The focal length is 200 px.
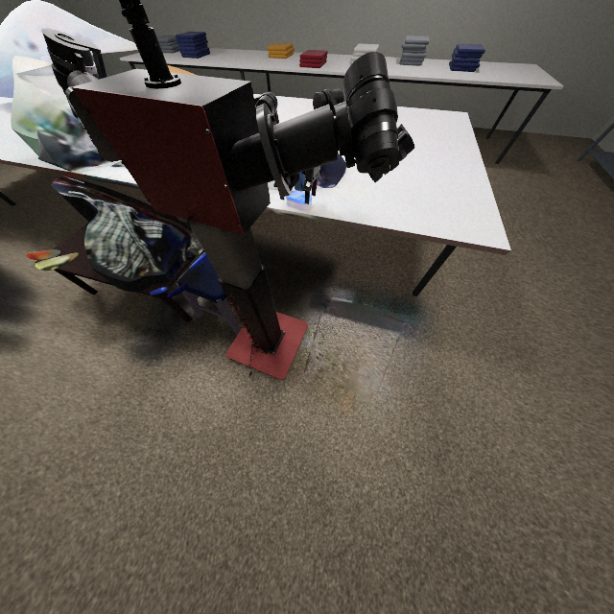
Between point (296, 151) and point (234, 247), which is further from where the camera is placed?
point (234, 247)

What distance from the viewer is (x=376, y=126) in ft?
1.239

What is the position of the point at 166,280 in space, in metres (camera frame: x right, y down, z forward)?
(-0.915, -0.172, 1.329)

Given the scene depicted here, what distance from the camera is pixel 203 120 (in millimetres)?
361

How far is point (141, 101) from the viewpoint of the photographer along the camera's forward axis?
375 mm

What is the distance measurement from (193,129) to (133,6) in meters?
0.180

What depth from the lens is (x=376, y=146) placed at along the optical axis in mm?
385

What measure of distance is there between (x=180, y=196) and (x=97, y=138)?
263 millimetres

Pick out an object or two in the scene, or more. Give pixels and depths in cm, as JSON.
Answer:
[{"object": "plaid clothes", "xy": [146, 233], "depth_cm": 130.8}]

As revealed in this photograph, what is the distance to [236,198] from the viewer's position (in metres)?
0.494

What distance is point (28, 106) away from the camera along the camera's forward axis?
1284 millimetres

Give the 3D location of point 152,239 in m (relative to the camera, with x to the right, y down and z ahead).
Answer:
(-0.990, -0.432, 1.304)

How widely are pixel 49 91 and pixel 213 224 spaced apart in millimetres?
2028

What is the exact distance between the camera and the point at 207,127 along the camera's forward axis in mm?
368

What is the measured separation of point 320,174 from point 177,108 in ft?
3.211

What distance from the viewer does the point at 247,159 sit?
0.431 m

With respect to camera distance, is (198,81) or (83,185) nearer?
(198,81)

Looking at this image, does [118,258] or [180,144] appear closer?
[180,144]
